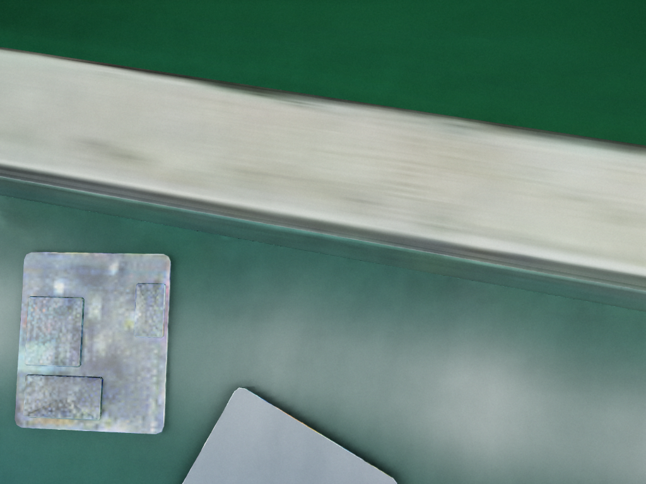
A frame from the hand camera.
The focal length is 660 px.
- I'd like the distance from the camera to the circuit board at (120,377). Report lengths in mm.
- Approx. 242 mm.
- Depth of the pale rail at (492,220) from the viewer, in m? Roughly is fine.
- Approx. 0.23 m.
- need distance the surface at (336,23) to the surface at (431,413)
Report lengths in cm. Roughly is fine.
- Approx. 15 cm.
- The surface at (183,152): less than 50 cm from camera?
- Yes.
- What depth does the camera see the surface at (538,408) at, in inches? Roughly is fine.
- Approx. 9 in.
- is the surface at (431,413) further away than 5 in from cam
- Yes.
